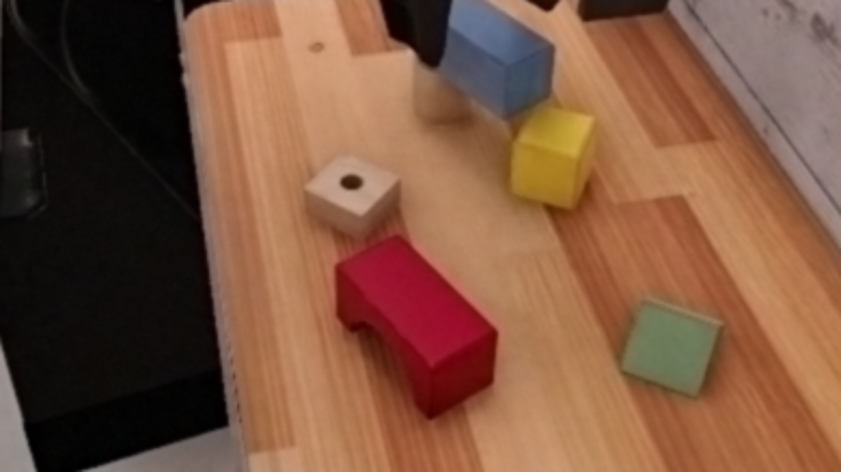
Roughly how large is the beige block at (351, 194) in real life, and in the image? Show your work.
True size ≈ 3.5 cm
Edge pixels: (315, 177), (390, 213)
Size in pixels = sqrt((390 - 315)^2 + (213 - 177)^2) = 83 px
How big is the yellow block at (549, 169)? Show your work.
True size ≈ 4.0 cm
Edge pixels: (541, 202), (564, 110)
Size in pixels = sqrt((564 - 541)^2 + (202 - 110)^2) = 95 px
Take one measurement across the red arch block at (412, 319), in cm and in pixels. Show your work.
True size ≈ 6.6 cm
Edge pixels: (354, 254), (477, 391)
Size in pixels = sqrt((477 - 354)^2 + (391 - 254)^2) = 184 px
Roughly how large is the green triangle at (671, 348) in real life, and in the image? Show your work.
True size ≈ 3.0 cm
Edge pixels: (630, 334), (711, 362)
Size in pixels = sqrt((711 - 630)^2 + (362 - 334)^2) = 86 px
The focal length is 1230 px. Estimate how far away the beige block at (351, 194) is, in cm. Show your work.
Depth = focal length * true size / size in pixels = 1230 * 3.5 / 83 = 51.9 cm
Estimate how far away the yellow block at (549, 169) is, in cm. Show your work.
Depth = focal length * true size / size in pixels = 1230 * 4.0 / 95 = 51.8 cm
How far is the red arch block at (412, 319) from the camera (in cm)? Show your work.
Depth = focal length * true size / size in pixels = 1230 * 6.6 / 184 = 44.1 cm
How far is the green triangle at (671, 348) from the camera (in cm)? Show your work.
Depth = focal length * true size / size in pixels = 1230 * 3.0 / 86 = 42.9 cm
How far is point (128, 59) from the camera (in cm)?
79.4
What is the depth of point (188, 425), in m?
1.066
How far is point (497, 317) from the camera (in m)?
0.466
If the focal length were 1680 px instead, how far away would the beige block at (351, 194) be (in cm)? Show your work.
Depth = focal length * true size / size in pixels = 1680 * 3.5 / 83 = 70.8 cm
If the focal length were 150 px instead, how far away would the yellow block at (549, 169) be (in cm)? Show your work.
Depth = focal length * true size / size in pixels = 150 * 4.0 / 95 = 6.3 cm
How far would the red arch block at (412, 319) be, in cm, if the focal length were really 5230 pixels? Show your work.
Depth = focal length * true size / size in pixels = 5230 * 6.6 / 184 = 187.6 cm
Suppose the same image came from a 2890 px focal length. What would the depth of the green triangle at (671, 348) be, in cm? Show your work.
Depth = focal length * true size / size in pixels = 2890 * 3.0 / 86 = 100.8 cm
